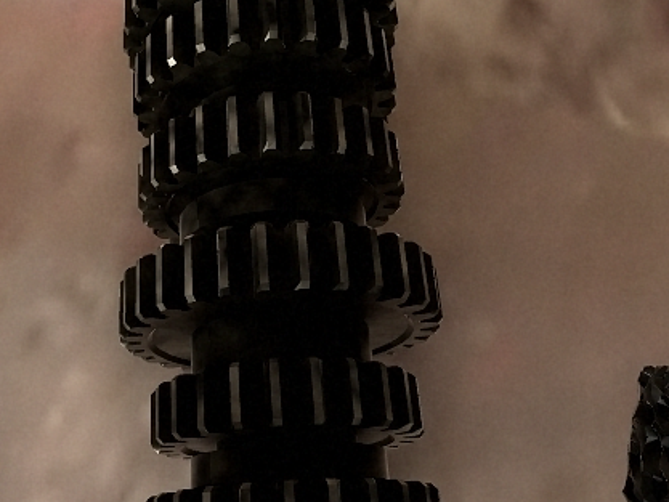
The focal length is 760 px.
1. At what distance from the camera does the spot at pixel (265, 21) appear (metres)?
0.12 m.
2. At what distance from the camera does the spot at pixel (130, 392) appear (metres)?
0.14 m.
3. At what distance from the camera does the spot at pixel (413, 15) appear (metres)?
0.19 m.
